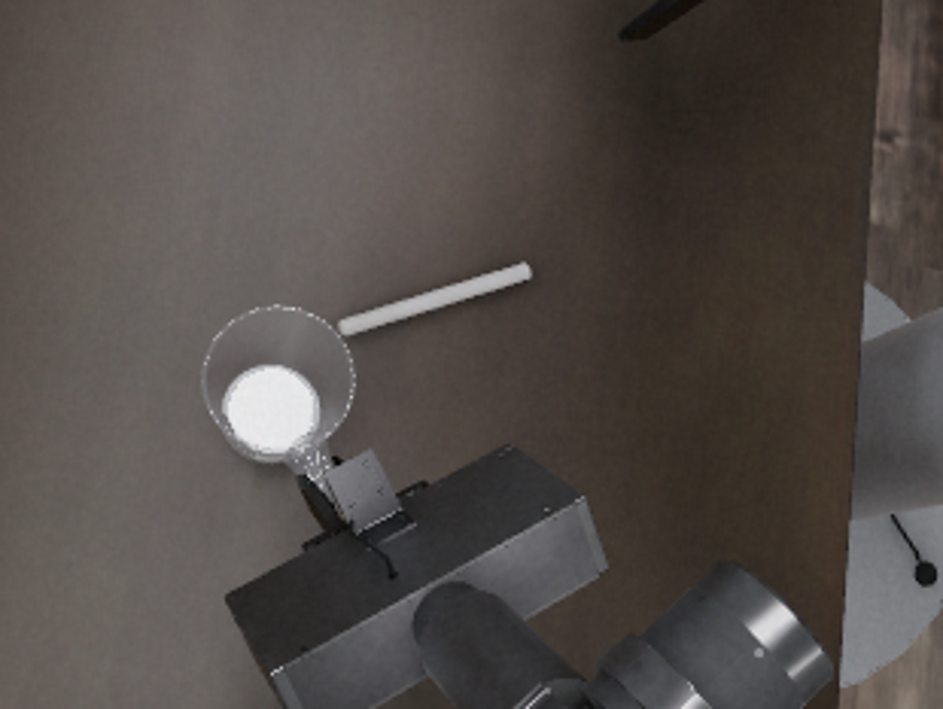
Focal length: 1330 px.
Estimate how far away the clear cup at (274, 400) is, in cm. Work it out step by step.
Physical size ≈ 9.1 cm
Endpoints: (265, 461), (289, 307)
Size in the image = √((289 − 265)² + (461 − 307)²) = 156 px
Distance from the camera = focal length × physical size ÷ size in the image = 1330 × 9.1 ÷ 156 = 77.6 cm
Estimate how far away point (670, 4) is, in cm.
76.6
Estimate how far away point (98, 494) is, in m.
0.82
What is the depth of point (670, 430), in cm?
91.2
